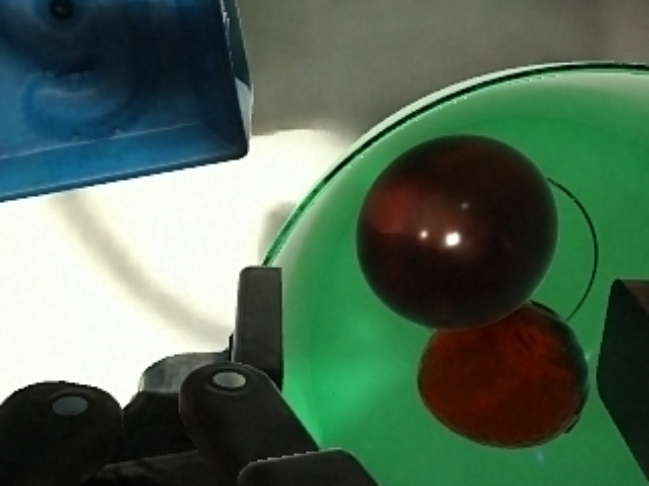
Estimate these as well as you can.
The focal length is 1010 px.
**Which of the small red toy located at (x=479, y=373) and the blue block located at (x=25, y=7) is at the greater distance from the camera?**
The small red toy is further.

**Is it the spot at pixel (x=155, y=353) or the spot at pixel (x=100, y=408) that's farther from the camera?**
The spot at pixel (x=155, y=353), it's more distant.

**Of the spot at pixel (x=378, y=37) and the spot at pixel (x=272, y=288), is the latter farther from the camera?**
No.

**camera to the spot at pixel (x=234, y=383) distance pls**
12.2 cm, roughly.

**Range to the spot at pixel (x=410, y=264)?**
Around 25.3 cm.

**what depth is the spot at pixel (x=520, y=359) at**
Its depth is about 27.2 cm.

